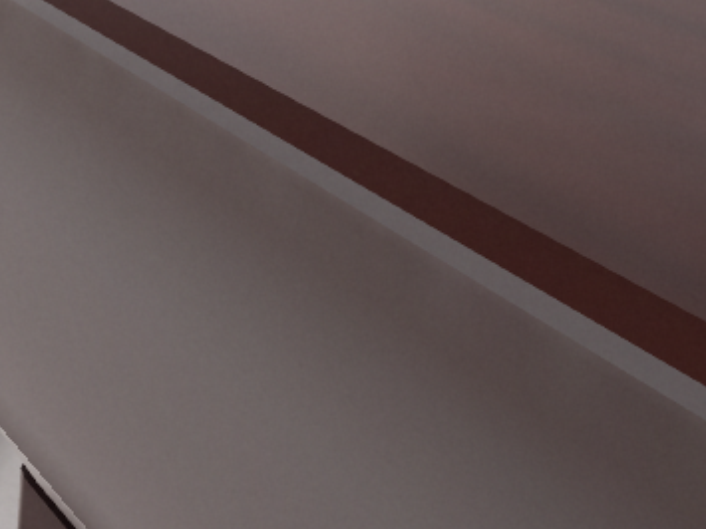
1. depth of point (211,24)
No need to be exact.
About 11 inches.
2. What is the depth value of point (231,223)? No need to be exact.
About 10 inches.
3. What is the distance between point (20,215) and point (231,223), measured point to point? No need to be exact.
About 3 inches.
4. How far away does point (24,512) sit from the point where this was shot? No need to be exact.
About 13 inches.
5. whether point (478,476) is farther from the viewer than point (484,2)
Nope.
6. Find the distance between point (20,215) and the camera. No need to be exact.
About 12 inches.
7. Distance from point (28,339) to point (24,512)? No need to be exact.
About 2 inches.
8. Can you measure point (211,24) to point (478,476)? No need to be exact.
About 4 inches.
